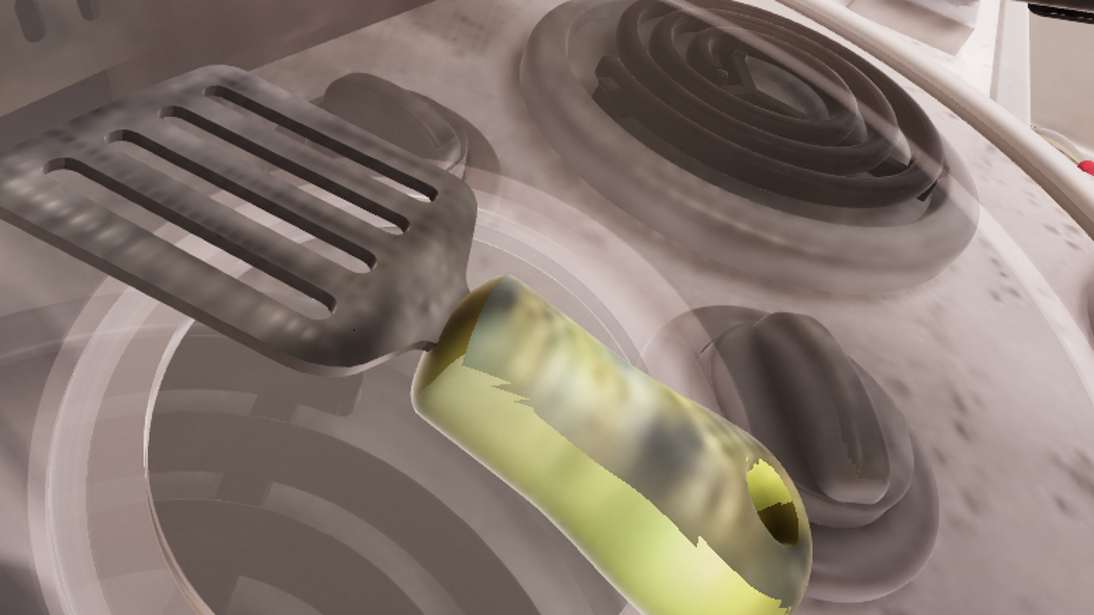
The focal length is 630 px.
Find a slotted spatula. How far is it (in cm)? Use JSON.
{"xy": [618, 462], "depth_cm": 5.9}
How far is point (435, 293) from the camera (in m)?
0.066
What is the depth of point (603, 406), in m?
0.060
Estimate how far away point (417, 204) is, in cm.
7.2
